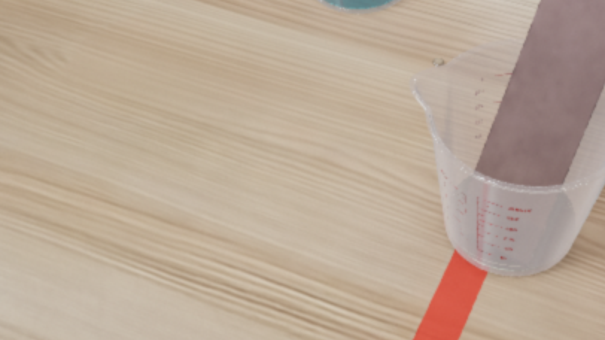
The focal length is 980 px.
(1) Depth reading at the clear measuring cup near (471, 91)?
A. 19 in
B. 11 in
C. 6 in
D. 33 in
Solution: A. 19 in
(2) Can you estimate how far the spot at (301, 21) is from the clear measuring cup near (471, 91)?
A. 4 in
B. 7 in
Solution: B. 7 in
(3) which is deeper the spot at (415, 157) or the spot at (184, 5)
A. the spot at (415, 157)
B. the spot at (184, 5)
Solution: B. the spot at (184, 5)
(4) Depth-wise, which is further back, the spot at (70, 333) or the spot at (301, 21)?
A. the spot at (301, 21)
B. the spot at (70, 333)
Solution: A. the spot at (301, 21)
(5) What distance separates the spot at (54, 145) from the camera?
A. 36 in
B. 58 in
C. 22 in
D. 14 in
Solution: C. 22 in
